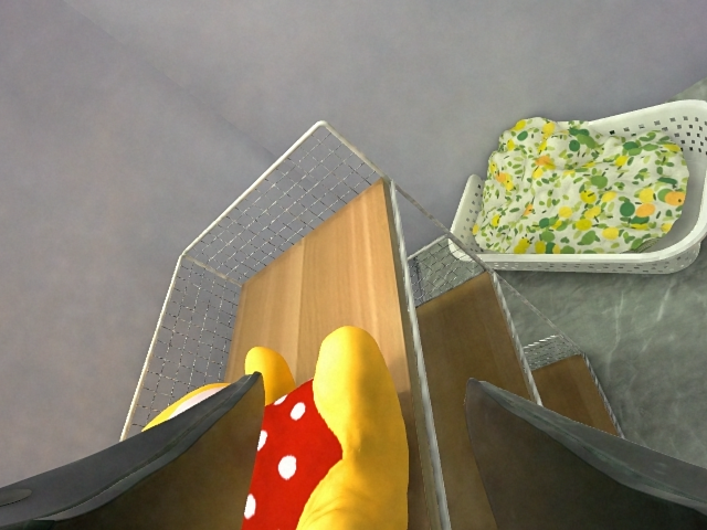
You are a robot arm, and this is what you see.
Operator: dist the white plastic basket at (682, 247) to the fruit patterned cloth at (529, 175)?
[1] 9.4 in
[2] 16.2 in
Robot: 1
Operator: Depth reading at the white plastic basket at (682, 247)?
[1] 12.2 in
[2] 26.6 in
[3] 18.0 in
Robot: 3
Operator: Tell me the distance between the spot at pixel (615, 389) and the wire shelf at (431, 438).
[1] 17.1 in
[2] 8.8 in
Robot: 1
